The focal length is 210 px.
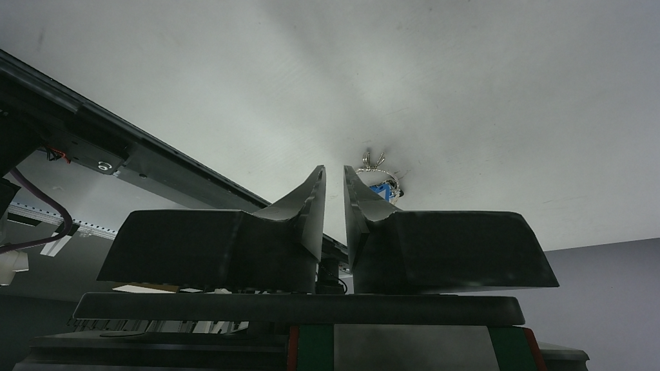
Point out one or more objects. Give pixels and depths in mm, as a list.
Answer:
- silver keyring (364, 158): 274 mm

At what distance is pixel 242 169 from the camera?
0.326 meters

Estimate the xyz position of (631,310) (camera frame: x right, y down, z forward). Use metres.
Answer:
(0.664, 0.275, 0.464)

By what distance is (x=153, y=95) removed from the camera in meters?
0.229

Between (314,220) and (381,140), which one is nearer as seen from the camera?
(314,220)

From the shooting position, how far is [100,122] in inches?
10.58

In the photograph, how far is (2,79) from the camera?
22.5 cm

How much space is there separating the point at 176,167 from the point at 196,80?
18.1 centimetres

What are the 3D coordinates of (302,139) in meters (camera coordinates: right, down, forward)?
(-0.035, -0.059, 0.270)

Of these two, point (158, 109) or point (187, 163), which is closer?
point (158, 109)

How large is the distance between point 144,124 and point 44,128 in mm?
101

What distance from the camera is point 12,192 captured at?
0.700ft

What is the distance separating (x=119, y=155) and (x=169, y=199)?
6.04 inches

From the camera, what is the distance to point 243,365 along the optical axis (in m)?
0.030

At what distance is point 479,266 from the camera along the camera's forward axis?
0.096ft

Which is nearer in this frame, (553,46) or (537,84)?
(553,46)

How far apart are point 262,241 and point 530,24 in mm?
249

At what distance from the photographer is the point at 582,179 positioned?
307 mm
